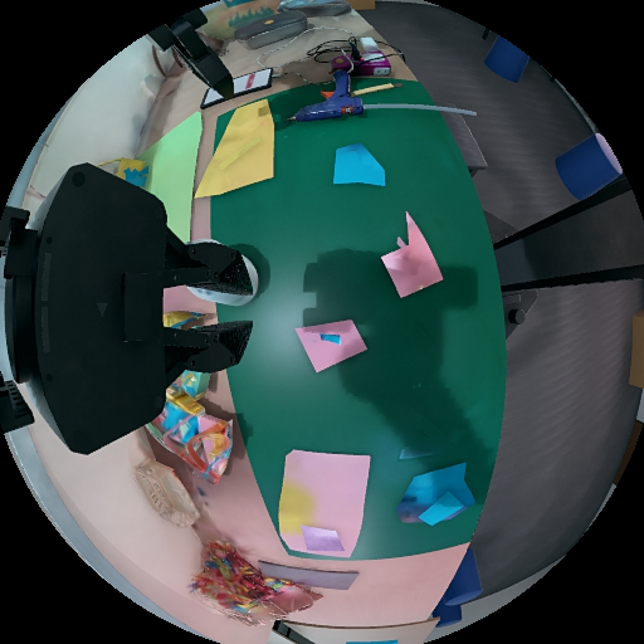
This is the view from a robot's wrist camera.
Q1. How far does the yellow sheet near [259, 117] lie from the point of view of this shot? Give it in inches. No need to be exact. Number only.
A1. 11

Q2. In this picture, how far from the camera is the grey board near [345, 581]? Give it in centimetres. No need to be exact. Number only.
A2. 30

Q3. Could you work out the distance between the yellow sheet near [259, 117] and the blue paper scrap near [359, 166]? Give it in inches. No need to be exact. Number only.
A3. 8

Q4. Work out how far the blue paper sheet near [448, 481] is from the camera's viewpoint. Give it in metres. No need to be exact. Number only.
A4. 0.27

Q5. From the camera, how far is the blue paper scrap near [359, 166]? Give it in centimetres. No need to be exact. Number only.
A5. 27

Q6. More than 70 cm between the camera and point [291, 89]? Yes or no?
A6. No

